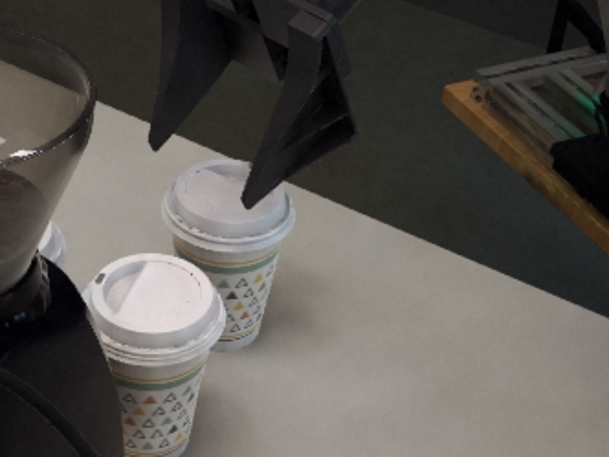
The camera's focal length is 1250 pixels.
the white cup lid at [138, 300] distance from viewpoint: 29.8 inches
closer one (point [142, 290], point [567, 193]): point [142, 290]
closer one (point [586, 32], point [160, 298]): point [160, 298]
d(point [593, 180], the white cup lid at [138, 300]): 25.5 inches
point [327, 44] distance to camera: 26.0 inches
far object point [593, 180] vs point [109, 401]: point [593, 180]
